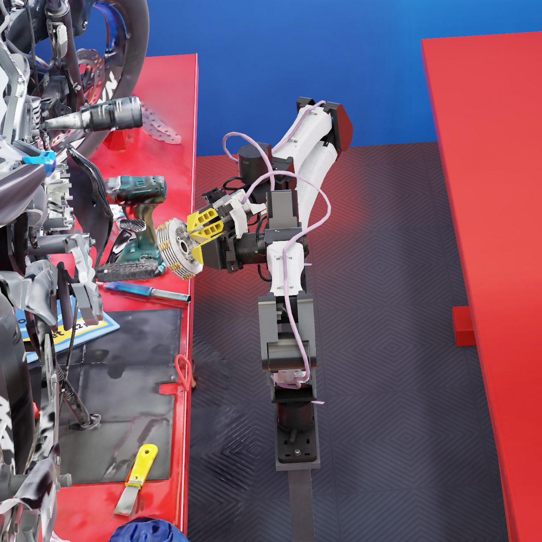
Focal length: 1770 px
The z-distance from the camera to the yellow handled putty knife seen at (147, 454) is 3.20 meters.
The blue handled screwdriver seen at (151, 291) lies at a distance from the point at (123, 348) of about 0.18 meters.
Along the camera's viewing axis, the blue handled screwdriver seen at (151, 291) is 3.61 meters out.
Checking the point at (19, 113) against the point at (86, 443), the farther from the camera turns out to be the point at (86, 443).
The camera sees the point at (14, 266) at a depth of 3.00 meters.
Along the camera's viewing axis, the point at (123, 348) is 3.48 meters out.
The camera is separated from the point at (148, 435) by 3.26 meters.
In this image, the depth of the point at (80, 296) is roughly 2.75 meters.
